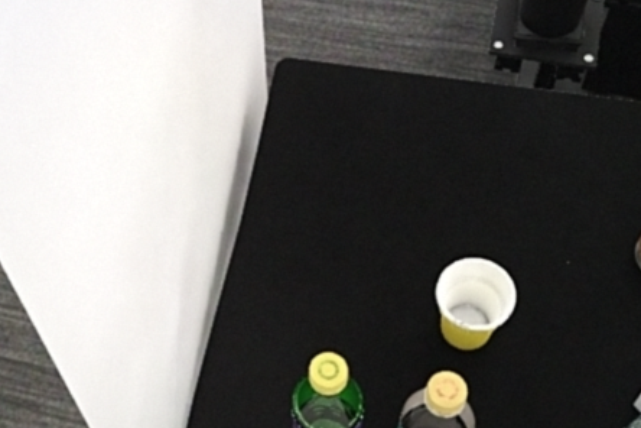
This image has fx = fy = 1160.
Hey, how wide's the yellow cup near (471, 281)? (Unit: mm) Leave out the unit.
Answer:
73
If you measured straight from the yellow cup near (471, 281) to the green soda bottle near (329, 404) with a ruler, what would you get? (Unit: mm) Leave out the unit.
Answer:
278
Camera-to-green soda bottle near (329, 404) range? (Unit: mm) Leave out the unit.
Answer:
945
